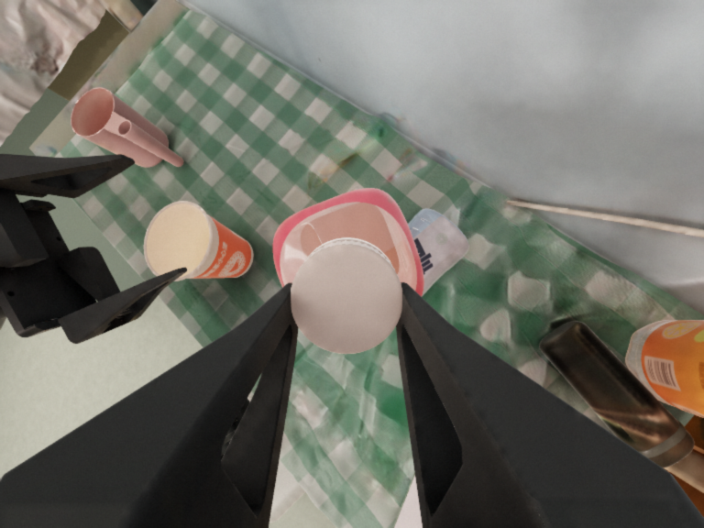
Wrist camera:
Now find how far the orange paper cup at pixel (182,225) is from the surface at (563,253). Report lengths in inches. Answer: approx. 18.2 inches
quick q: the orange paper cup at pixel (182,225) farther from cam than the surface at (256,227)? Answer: no
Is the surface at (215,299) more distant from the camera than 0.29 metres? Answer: yes
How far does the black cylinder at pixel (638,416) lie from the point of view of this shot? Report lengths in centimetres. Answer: approx. 27.1 centimetres
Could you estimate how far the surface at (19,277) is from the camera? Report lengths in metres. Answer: approx. 0.206 metres
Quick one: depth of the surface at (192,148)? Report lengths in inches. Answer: approx. 19.0 inches
